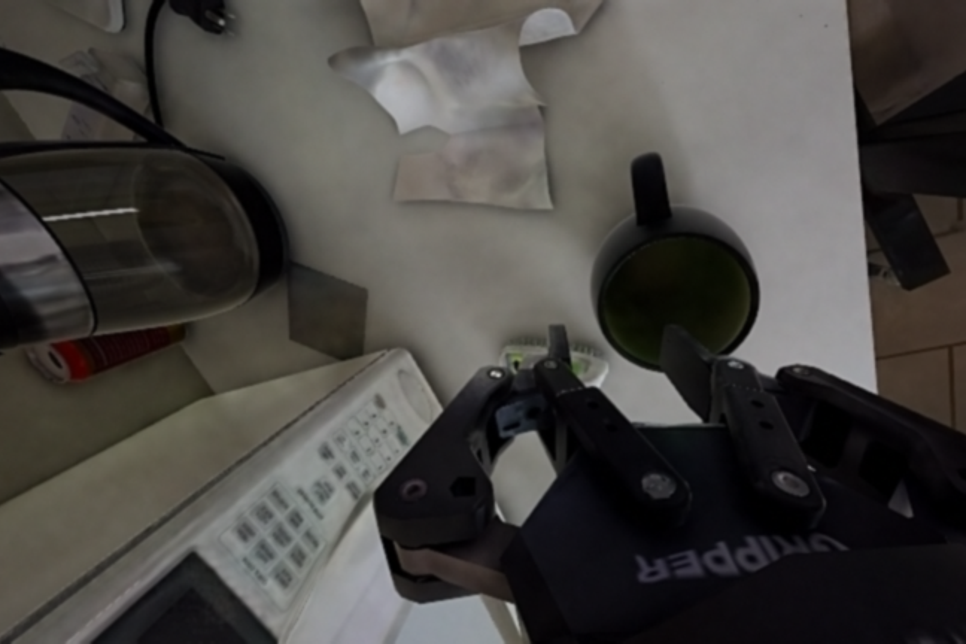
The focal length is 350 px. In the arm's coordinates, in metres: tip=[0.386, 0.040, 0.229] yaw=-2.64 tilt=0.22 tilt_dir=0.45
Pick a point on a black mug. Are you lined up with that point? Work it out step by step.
Black mug: at (720, 275)
Going straight down, the gripper lands at: (616, 264)
Gap right in the image: about 0.079 m
Gap up in the image: about -0.004 m
Image right, in the arm's axes = (cos(yaw), sin(yaw)) = (cos(-2.64), sin(-2.64)) = (-0.877, -0.481)
Image up, in the arm's axes = (-sin(yaw), cos(yaw)) = (0.481, -0.877)
Move = gap right * image right + gap up * image up = 0.079 * (-0.877, -0.481) + (-0.004) * (0.481, -0.877) = (-0.071, -0.034) m
Target = tip + move = (0.386, 0.040) + (-0.071, -0.034) = (0.315, 0.006) m
Distance to move = sqrt((-0.071)^2 + (-0.034)^2) = 0.079 m
Lined up (within 0.02 m)? 0.079 >= 0.02, so no
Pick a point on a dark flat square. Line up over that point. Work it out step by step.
Dark flat square: at (319, 322)
Going straight down, the gripper lands at: (616, 264)
Gap right in the image: about -0.343 m
Gap up in the image: about -0.083 m
Image right, in the arm's axes = (cos(yaw), sin(yaw)) = (cos(-2.64), sin(-2.64)) = (-0.877, -0.481)
Image up, in the arm's axes = (-sin(yaw), cos(yaw)) = (0.481, -0.877)
Move = gap right * image right + gap up * image up = -0.343 * (-0.877, -0.481) + (-0.083) * (0.481, -0.877) = (0.261, 0.238) m
Target = tip + move = (0.386, 0.040) + (0.261, 0.238) = (0.647, 0.278) m
Distance to move = sqrt(0.261^2 + 0.238^2) = 0.353 m
Lined up to begin with (within 0.02 m)? 0.353 >= 0.02, so no
